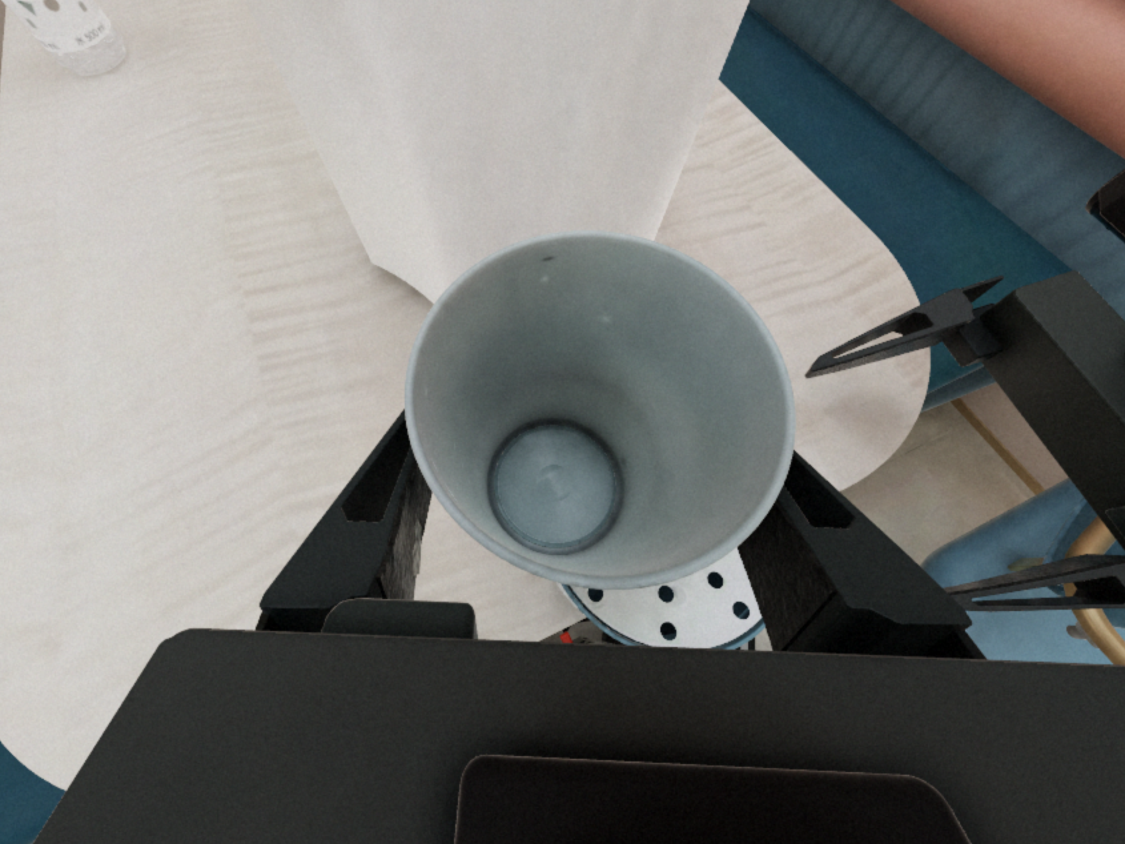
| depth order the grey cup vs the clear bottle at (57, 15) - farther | the clear bottle |
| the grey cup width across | 0.074 m |
